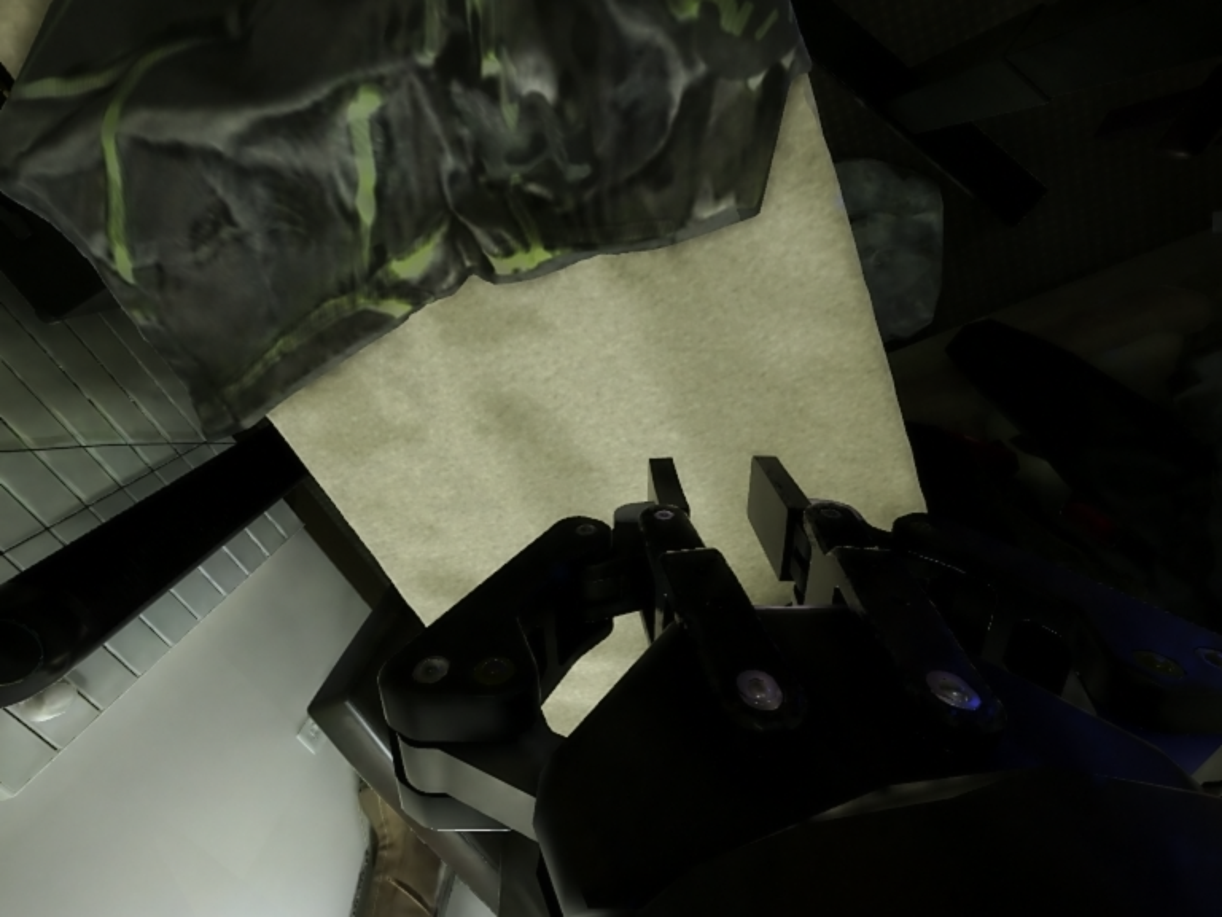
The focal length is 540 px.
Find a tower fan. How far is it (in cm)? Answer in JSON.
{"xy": [202, 502], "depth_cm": 94.8}
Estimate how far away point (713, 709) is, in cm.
7.3
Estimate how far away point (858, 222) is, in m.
1.155
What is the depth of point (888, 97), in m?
0.986
